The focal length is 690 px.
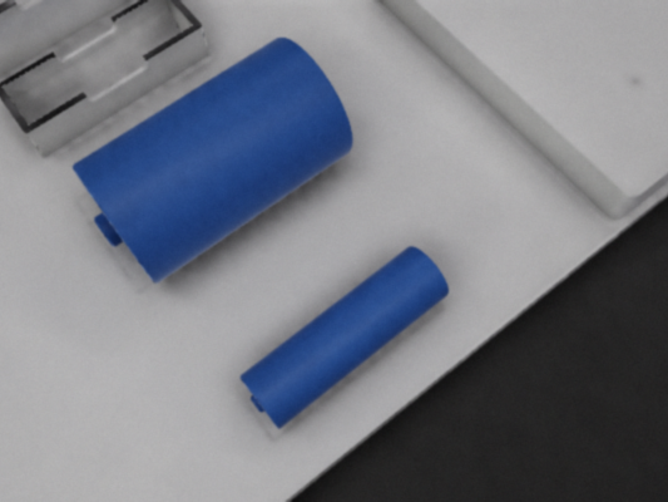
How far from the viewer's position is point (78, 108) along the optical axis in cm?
18.0

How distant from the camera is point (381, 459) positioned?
16.0 cm

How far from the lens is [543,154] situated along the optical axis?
181 mm

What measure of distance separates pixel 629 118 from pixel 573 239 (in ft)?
0.105

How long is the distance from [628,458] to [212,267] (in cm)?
10.8

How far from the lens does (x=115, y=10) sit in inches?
8.10

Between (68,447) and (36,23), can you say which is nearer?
(68,447)

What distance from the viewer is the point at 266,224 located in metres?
0.177

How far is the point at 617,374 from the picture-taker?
16.7cm

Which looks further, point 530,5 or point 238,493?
point 530,5

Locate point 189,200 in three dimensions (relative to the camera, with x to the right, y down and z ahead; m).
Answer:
(-0.031, -0.011, 0.149)

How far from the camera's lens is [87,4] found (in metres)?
0.198

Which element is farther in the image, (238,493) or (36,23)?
(36,23)

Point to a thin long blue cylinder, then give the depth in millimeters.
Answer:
(322, 352), 149 millimeters

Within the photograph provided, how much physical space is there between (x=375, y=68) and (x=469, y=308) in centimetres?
7.4

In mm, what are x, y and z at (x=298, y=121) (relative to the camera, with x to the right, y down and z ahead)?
(-8, -29, 155)

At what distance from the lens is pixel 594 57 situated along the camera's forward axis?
0.178 m

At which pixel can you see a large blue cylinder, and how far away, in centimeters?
(258,156), 15.3 centimeters

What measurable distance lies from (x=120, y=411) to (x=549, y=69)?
0.134 meters
